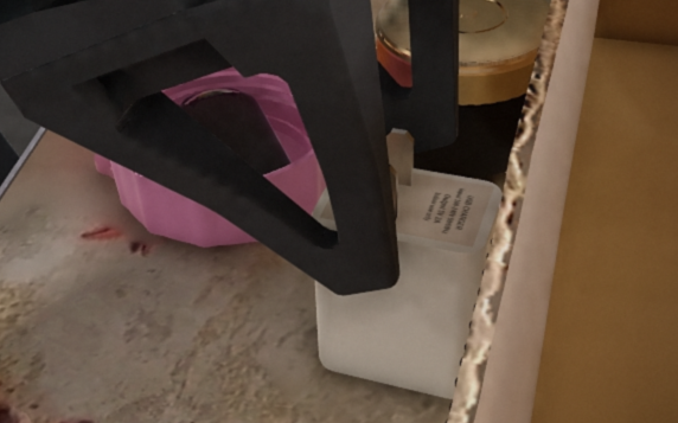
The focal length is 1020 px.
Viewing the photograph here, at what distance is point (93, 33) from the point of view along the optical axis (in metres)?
0.162

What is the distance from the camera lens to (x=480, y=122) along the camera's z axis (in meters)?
0.294

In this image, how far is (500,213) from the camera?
0.133 meters

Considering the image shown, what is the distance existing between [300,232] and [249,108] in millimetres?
126

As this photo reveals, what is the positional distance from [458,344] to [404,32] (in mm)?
105

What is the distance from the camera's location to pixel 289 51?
156mm

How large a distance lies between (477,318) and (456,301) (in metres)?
0.103

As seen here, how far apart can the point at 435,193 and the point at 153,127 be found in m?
0.070

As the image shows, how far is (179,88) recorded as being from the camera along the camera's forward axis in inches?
12.81

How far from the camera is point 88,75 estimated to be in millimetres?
167

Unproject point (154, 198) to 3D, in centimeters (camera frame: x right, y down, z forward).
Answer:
(-5.1, -0.4, 28.2)

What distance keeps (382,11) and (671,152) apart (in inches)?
3.79

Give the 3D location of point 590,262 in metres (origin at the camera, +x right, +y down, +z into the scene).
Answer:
(0.067, 0.014, 0.274)

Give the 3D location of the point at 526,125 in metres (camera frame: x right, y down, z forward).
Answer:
(0.026, -0.012, 0.142)

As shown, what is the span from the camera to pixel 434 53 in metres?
0.230

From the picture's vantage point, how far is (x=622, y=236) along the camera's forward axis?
0.282m

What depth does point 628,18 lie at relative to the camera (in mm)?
356
